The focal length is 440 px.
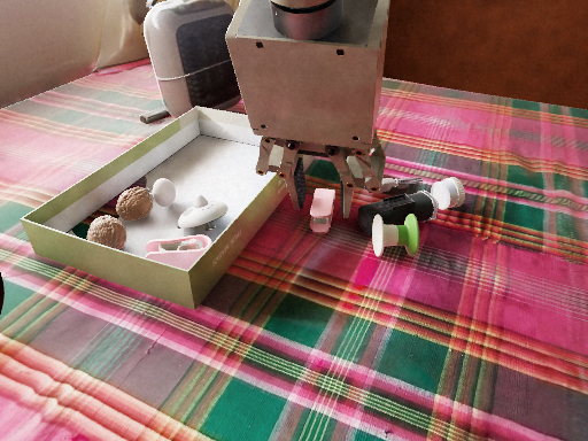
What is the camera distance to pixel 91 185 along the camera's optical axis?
1.301 ft

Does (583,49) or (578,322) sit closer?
(578,322)

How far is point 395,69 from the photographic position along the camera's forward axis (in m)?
1.447

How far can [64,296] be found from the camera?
32.4cm

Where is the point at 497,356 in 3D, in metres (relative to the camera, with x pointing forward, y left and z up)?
(0.288, -0.133, -0.089)

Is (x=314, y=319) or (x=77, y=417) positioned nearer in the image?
(x=77, y=417)

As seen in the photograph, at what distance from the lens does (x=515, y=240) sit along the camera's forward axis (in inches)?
15.15

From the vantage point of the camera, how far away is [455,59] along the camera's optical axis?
135.6 centimetres

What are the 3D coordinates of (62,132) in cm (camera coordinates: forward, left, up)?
(55.1, 28.8, 10.9)

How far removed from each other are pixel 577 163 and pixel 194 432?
1.601 feet

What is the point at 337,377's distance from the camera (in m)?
0.275

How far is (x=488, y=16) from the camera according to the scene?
126.1 cm

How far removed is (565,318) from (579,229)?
124mm

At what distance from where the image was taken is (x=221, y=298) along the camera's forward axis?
32.6 cm

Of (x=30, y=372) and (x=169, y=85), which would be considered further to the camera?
(x=169, y=85)

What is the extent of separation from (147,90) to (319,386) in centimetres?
55.5

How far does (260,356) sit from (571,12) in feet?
4.386
